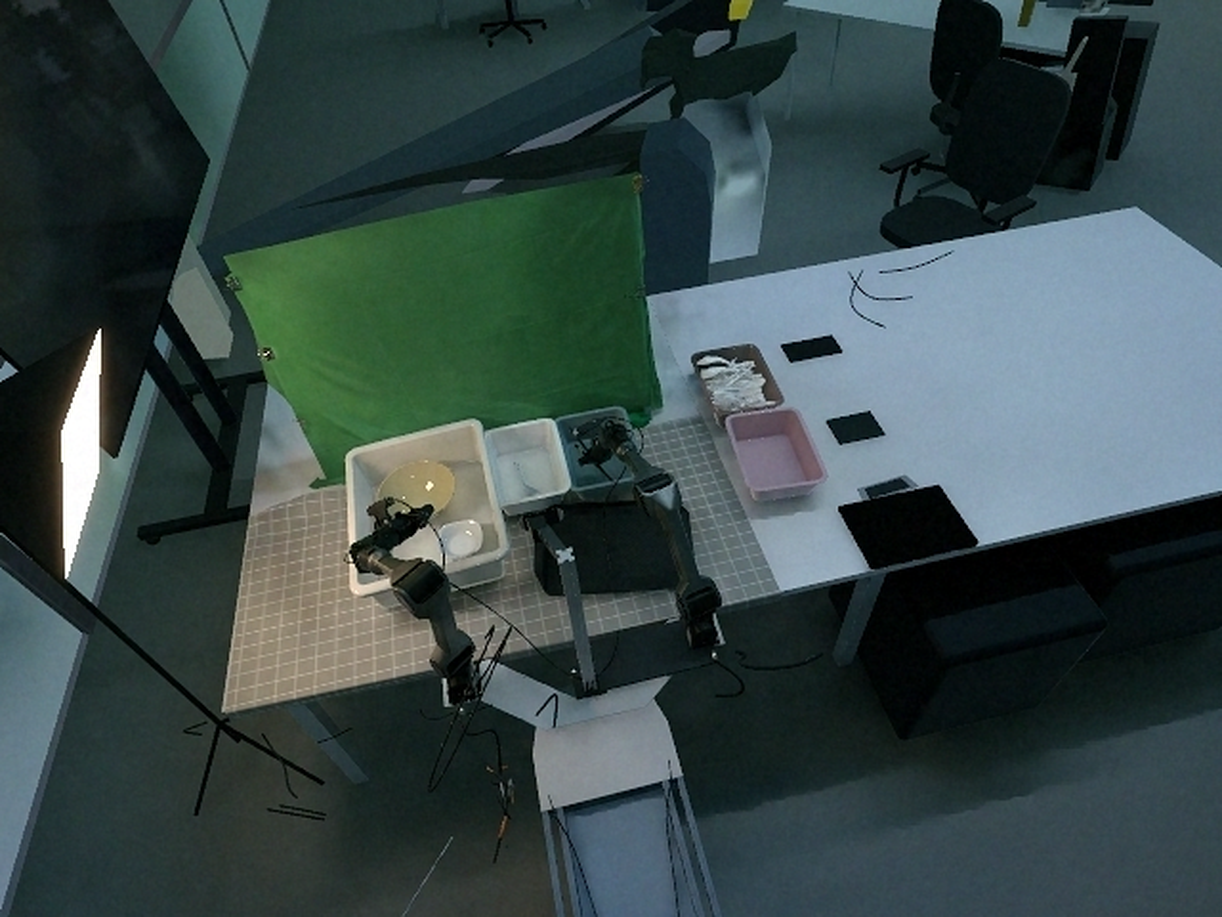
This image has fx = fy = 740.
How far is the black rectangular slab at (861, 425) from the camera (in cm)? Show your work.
Physical span ≈ 15.0 cm
Edge pixels: (832, 432), (878, 422)
Apparent span = √((878 − 832)² + (432 − 422)²) = 47 px
Depth = focal length × physical span ÷ apparent span = 740 × 15.0 ÷ 47 = 236.2 cm
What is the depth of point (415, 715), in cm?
253.9
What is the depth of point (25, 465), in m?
1.265
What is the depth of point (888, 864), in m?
2.152
